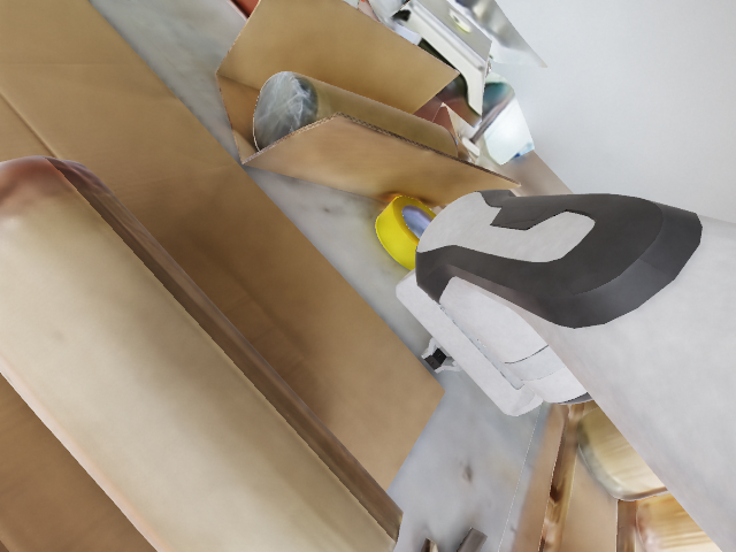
**Question:** Which object, point (585, 265) or point (28, 145), has more distance to the camera?
**Answer:** point (28, 145)

**Question:** Is it point (104, 138) or point (373, 516) that's closer to the camera?
**Answer:** point (373, 516)

**Question:** What is the distance between the camera and point (30, 392) in inches? Number only.
**Answer:** 10.2

